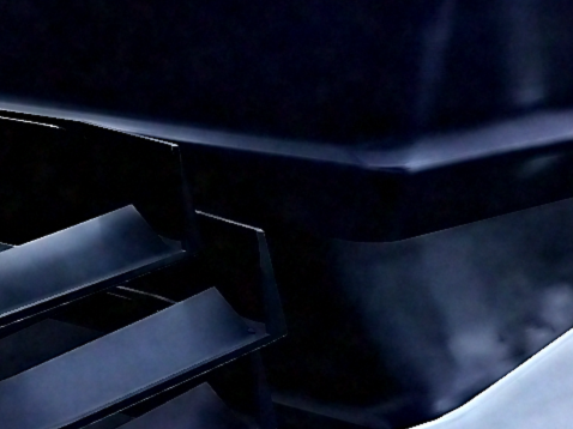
> Work out which of the spot at x=131, y=426 and the spot at x=478, y=328 is closer to the camera. Reply in plain English.
Comparing the spot at x=131, y=426 with the spot at x=478, y=328, the nearer to the camera is the spot at x=131, y=426.
> Depth estimate for the spot at x=35, y=145, please. In inches, please. Reply in plain English.
Relative to the camera, the spot at x=35, y=145 sits at a depth of 18.4 in.
> How far is the spot at x=267, y=25 from the spot at x=366, y=364 in inches? Reply in plain English.
The estimated distance from the spot at x=366, y=364 to the spot at x=267, y=25 is 3.9 in.
> Along the viewing direction, how far away is the spot at x=267, y=25 in inches? Reply in plain English.
The depth of the spot at x=267, y=25 is 18.2 in.
> Please report the distance between the lens and the spot at x=366, y=364. In inches, please. Reply in plain English.
The camera's distance to the spot at x=366, y=364 comes out to 18.8 in.
> Estimate how far from the lens the spot at x=408, y=366 is. In inches, please. Reply in plain English.
The spot at x=408, y=366 has a depth from the camera of 18.9 in.
> The spot at x=408, y=366 is how far from the spot at x=131, y=426 in inches? Reply in plain English.
The spot at x=131, y=426 and the spot at x=408, y=366 are 3.7 in apart.
